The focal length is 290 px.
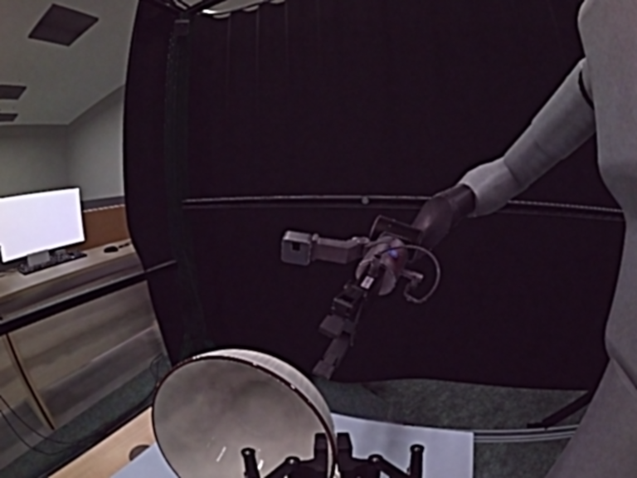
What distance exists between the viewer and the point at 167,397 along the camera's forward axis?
14.6 cm

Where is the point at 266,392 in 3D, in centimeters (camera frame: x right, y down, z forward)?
(-3.6, 10.7, 18.1)

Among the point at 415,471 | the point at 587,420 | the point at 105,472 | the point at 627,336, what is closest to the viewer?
the point at 415,471

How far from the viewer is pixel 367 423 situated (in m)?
0.427

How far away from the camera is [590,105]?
0.243m

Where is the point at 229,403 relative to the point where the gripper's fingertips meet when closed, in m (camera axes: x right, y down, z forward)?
(-0.072, 0.001, 0.040)

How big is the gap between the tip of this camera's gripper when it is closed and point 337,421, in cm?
35.8

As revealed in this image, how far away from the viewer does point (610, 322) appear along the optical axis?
0.173 meters

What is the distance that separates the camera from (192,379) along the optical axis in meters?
0.166

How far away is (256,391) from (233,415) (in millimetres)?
30

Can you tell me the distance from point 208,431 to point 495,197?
1.828ft

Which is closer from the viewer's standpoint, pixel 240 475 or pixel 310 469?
pixel 310 469

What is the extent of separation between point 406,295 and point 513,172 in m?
0.368

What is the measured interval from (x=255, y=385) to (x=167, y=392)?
0.200 ft

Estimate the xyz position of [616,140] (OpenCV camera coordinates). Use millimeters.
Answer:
(258, -85, 146)

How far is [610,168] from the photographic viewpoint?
6.50 inches

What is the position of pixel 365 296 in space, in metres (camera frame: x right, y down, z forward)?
(0.048, 0.060, 0.294)

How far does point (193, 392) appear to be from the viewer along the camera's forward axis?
0.170 metres

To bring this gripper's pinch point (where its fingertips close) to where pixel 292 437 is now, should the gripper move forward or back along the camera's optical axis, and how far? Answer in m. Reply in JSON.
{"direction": "forward", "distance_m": 0.031}

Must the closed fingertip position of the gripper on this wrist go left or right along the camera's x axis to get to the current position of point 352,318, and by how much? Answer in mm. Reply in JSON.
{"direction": "right", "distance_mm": 30}

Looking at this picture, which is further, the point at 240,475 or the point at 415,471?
the point at 240,475

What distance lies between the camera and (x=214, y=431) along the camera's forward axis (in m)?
0.172

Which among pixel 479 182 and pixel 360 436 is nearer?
pixel 360 436

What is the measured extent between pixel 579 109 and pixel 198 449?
1.873 ft

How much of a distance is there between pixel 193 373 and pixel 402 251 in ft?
1.086

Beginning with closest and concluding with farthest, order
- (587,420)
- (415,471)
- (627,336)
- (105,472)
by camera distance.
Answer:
(415,471) → (627,336) → (587,420) → (105,472)

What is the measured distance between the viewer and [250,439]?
175 millimetres
